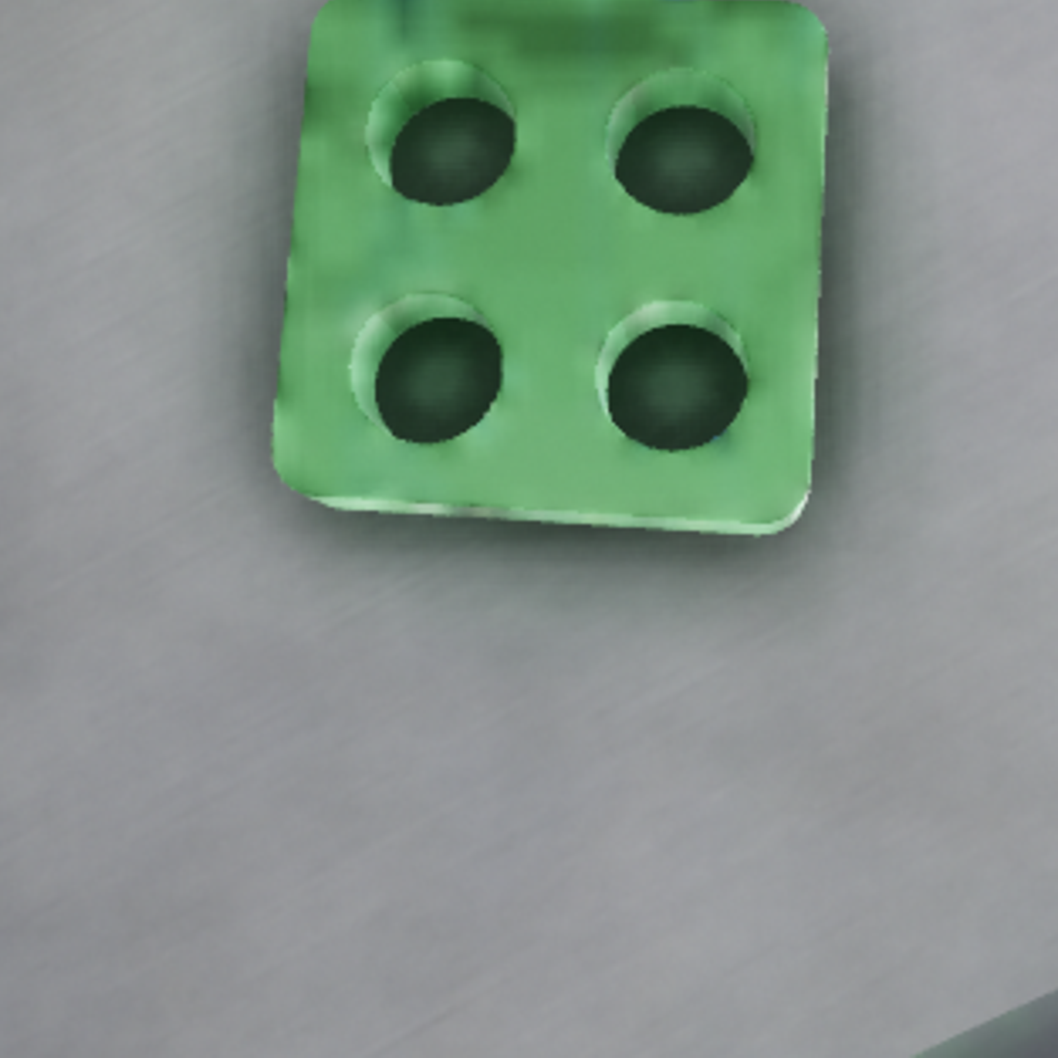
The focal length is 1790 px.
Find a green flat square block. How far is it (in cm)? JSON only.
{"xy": [566, 96], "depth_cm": 14.6}
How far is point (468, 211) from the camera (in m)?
0.145
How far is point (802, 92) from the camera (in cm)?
14.6
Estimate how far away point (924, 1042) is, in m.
0.146
